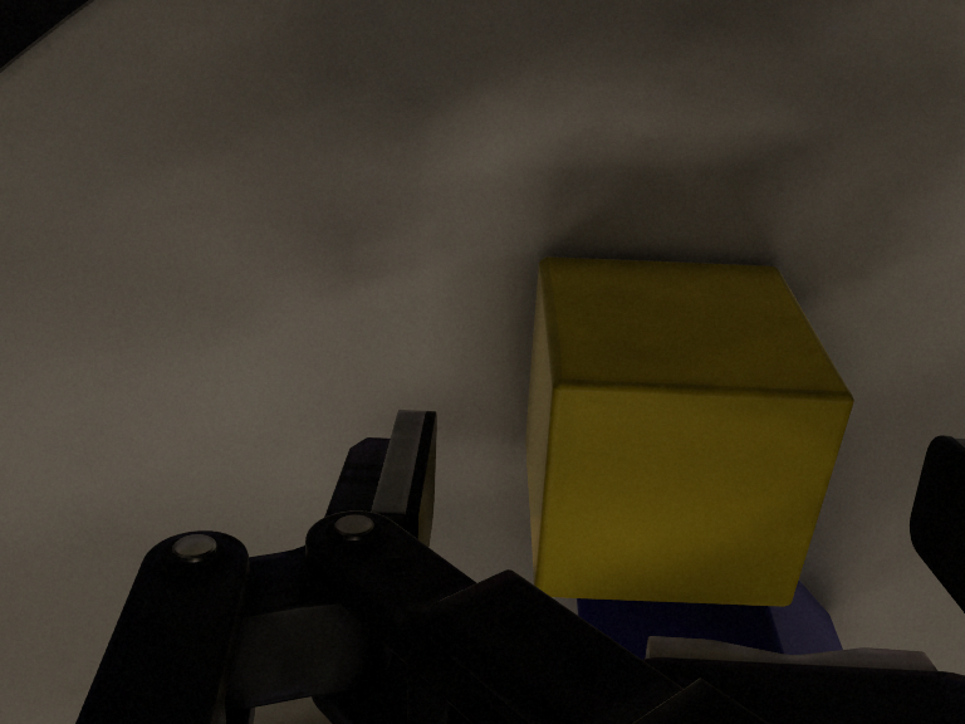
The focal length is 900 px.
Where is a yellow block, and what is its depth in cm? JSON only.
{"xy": [643, 361], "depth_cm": 15.3}
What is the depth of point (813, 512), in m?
0.159
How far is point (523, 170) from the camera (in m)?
0.178
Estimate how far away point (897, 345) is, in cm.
19.8
